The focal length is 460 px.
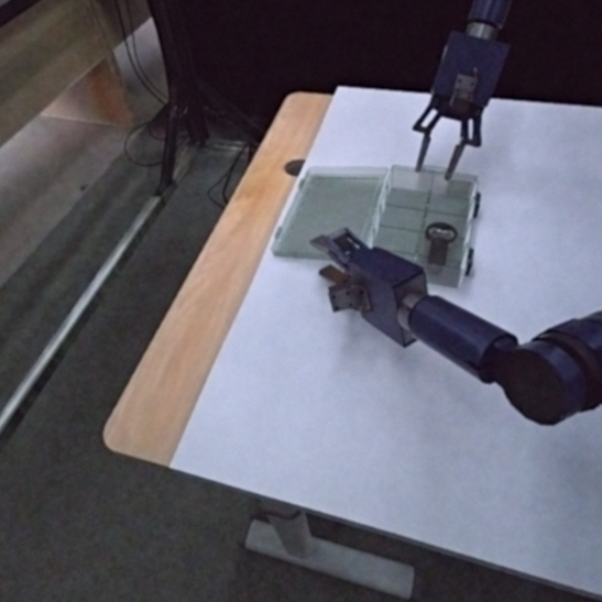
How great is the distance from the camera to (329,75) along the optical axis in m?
1.785

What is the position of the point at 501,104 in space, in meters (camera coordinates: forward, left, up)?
(0.872, -0.379, 0.372)

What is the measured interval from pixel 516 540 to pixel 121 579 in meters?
0.942

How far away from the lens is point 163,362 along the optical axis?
1.972 ft

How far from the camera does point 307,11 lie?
1.638m

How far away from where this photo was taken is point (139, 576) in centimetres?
103.6

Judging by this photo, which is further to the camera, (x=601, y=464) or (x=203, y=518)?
(x=203, y=518)

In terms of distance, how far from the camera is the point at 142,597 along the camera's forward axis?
1012mm

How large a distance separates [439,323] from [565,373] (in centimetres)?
11.2

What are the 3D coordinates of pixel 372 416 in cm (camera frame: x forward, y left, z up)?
(51.5, -8.0, -12.9)

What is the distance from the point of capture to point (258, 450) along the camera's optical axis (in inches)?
19.71

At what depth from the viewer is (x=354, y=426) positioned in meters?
0.510

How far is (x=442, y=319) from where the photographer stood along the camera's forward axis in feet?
1.355

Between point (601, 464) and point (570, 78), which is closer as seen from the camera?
point (601, 464)

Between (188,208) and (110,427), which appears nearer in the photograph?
(110,427)

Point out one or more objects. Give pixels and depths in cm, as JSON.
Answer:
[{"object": "black bottle opener", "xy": [440, 247], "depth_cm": 64.3}]

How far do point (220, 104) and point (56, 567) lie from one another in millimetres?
1596

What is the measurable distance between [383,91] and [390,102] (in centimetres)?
4.3
